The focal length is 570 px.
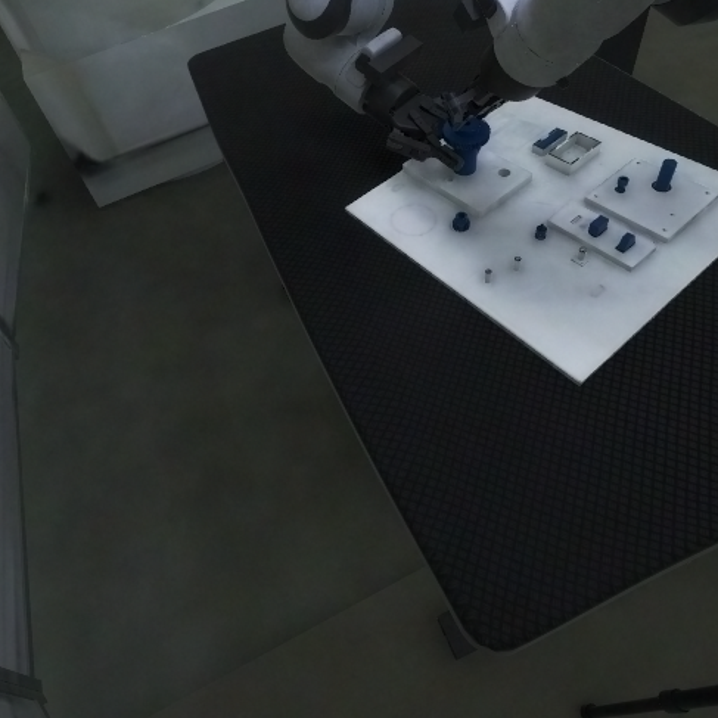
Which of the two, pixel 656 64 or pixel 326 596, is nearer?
pixel 326 596

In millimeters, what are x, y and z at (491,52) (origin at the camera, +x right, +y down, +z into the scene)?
(136, -328, 560)

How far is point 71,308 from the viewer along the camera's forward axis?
1.739 meters

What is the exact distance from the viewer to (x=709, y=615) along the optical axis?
47.74 inches

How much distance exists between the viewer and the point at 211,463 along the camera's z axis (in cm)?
143.3

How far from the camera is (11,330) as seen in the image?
1648 millimetres

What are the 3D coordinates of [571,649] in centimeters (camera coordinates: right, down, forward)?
(36.4, 49.2, 119.9)

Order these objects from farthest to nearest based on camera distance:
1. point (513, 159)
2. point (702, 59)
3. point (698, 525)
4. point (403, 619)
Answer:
point (702, 59), point (403, 619), point (513, 159), point (698, 525)

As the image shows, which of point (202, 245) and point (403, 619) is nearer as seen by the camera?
point (403, 619)

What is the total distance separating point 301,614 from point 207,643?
0.646ft

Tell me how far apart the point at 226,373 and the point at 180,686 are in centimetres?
68.6

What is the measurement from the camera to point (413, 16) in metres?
1.092

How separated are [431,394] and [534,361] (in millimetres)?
118

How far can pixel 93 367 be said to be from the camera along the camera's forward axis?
161.1 centimetres

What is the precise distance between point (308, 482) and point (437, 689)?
44.8cm

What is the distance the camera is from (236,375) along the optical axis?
155.8 centimetres

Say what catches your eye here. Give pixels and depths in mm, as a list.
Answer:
- white board [605, 298]: 675 mm

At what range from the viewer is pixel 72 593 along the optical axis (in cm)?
130.5
